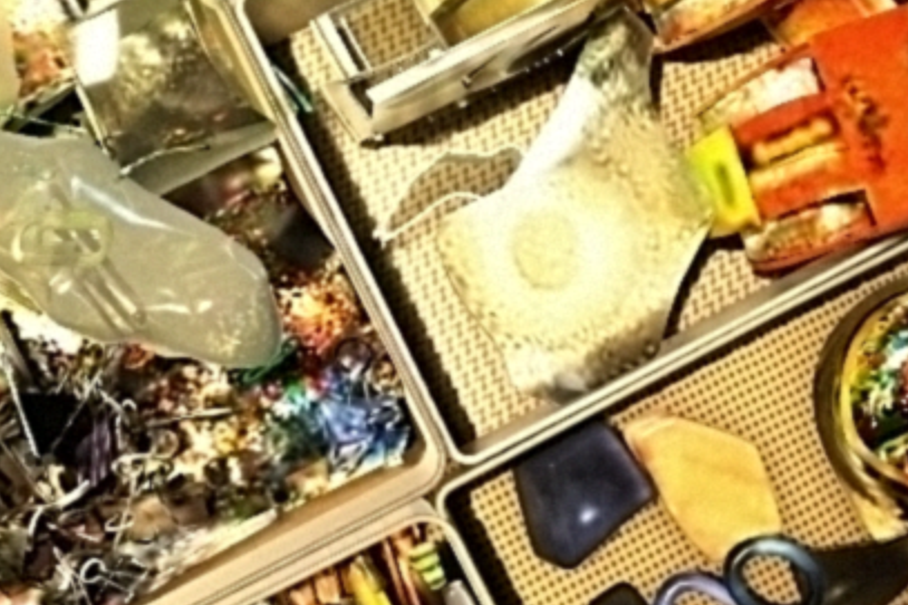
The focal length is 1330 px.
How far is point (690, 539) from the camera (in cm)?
42.8
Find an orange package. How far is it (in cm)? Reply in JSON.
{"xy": [790, 139], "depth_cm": 37.5}
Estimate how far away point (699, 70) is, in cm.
44.8
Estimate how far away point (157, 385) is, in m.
0.397
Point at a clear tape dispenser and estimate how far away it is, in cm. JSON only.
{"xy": [478, 25], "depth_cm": 37.8}
